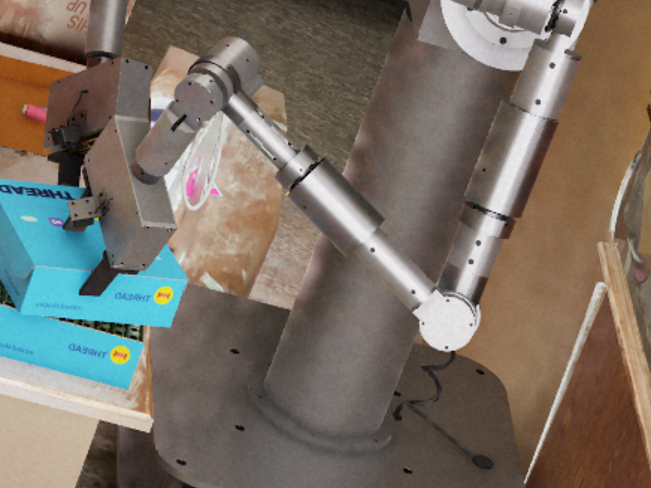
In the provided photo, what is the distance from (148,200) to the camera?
4.084 meters

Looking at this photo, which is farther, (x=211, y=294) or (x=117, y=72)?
(x=211, y=294)

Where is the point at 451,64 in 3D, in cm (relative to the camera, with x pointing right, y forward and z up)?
(14.8, 444.8, 21.1)

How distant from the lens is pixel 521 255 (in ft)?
17.139

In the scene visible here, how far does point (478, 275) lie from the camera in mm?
4082

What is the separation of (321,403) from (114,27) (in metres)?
0.577

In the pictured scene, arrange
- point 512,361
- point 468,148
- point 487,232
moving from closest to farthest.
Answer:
point 487,232 → point 468,148 → point 512,361

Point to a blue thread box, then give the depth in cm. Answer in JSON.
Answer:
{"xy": [41, 335], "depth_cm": 423.0}

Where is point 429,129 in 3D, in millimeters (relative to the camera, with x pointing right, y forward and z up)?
(123, 4486, 136)

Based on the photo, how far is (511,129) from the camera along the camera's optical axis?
13.267 feet

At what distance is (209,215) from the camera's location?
5.120 m

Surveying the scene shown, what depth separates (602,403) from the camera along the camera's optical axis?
4.579 m

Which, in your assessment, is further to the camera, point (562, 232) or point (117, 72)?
point (562, 232)

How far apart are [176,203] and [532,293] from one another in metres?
0.496

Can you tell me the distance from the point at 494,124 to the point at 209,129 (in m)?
1.119

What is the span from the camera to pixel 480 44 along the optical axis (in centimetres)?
424.2

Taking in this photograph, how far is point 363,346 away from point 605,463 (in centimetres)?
33.9

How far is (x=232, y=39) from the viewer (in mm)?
4060
